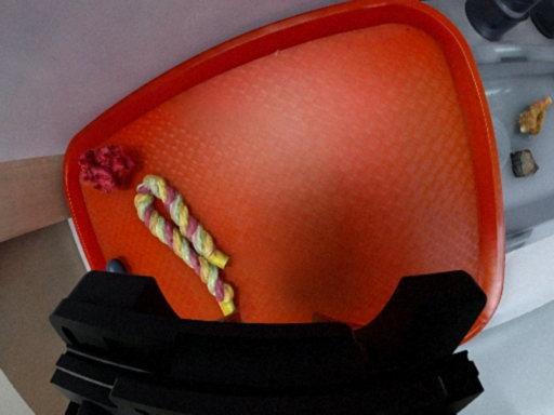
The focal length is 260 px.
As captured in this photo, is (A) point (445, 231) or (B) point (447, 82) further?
(A) point (445, 231)

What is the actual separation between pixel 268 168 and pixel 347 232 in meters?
0.077

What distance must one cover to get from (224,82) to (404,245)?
0.616 ft

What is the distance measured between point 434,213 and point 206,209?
0.182 metres

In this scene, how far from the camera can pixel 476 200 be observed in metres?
0.164

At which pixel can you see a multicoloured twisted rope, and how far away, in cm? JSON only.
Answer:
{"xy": [180, 212], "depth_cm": 20.5}

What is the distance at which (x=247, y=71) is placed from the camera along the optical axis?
17.9cm

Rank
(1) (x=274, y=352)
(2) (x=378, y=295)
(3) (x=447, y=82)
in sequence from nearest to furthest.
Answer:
1. (1) (x=274, y=352)
2. (3) (x=447, y=82)
3. (2) (x=378, y=295)

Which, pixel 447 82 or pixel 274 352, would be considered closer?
pixel 274 352

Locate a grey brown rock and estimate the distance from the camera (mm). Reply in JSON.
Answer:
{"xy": [518, 161], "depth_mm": 184}

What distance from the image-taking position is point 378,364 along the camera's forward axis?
0.058m

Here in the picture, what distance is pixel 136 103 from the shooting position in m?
0.191

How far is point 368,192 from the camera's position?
182mm

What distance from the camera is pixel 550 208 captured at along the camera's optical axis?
0.167 meters

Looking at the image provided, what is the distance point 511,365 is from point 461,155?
0.961ft

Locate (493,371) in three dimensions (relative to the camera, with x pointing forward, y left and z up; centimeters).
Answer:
(20.0, -27.1, -20.4)

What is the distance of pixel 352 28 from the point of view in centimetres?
15.5

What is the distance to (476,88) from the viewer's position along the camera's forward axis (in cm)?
13.4

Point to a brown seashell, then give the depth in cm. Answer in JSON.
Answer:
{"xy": [535, 124], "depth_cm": 16.5}

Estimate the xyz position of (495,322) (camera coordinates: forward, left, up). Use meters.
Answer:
(0.186, -0.225, -0.119)
